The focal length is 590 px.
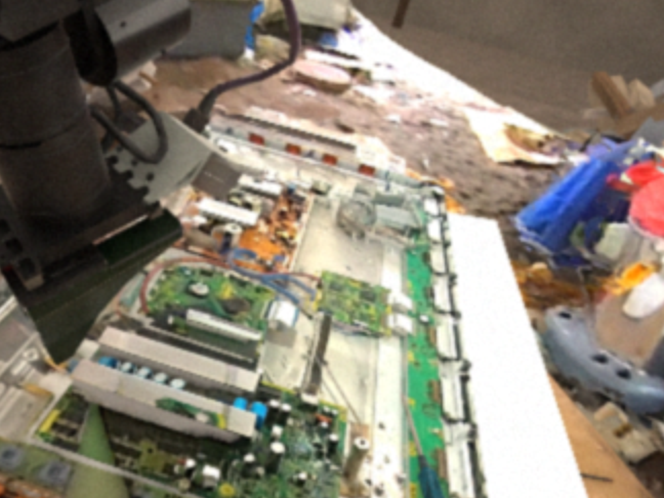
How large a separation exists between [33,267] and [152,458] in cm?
32.0

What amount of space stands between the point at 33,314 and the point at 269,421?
37.1 cm

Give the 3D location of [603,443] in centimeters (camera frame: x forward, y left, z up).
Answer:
(128.5, -54.5, -39.4)

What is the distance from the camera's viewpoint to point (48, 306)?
30.7 cm

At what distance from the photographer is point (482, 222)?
129.3 cm

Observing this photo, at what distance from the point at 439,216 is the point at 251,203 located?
433 mm

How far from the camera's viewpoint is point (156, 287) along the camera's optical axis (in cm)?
75.9

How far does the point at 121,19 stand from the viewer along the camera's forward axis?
0.287m

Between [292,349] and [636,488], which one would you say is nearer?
[292,349]

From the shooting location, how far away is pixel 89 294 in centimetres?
32.7

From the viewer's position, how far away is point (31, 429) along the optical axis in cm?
55.7

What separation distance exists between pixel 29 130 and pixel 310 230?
0.808 meters

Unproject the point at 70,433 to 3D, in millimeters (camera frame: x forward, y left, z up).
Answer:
(549, 252, -178)

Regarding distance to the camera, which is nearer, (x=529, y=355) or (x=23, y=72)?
(x=23, y=72)

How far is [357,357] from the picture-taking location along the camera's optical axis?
2.621 ft

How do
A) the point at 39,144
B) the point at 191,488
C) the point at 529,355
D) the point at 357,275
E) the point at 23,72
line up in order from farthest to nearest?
1. the point at 357,275
2. the point at 529,355
3. the point at 191,488
4. the point at 39,144
5. the point at 23,72

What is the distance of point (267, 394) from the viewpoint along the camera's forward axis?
645 millimetres
